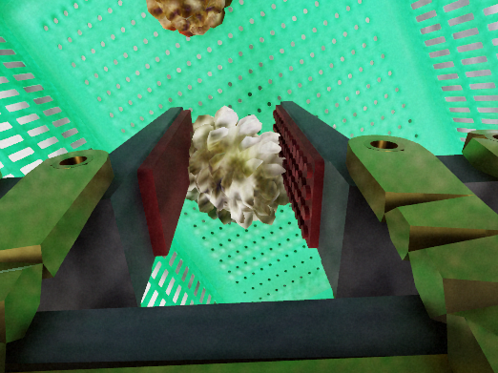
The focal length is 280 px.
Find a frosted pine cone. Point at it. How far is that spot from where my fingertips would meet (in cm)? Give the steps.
Where the fingertips would meet: at (233, 135), depth ≈ 10.9 cm
Frosted pine cone: at (251, 193), depth ≈ 8.2 cm
Forward = object depth − fingertip depth = 8.2 − 10.9 = -2.7 cm
Right of the fingertips ≈ 0.6 cm
Down from the fingertips ≈ 1.9 cm
Total distance = √(forward² + right² + down²) = √((-2.7)² + 0.6² + 1.9²) = 3.4 cm
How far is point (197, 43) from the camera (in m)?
0.169
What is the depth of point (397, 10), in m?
0.165
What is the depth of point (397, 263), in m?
0.048
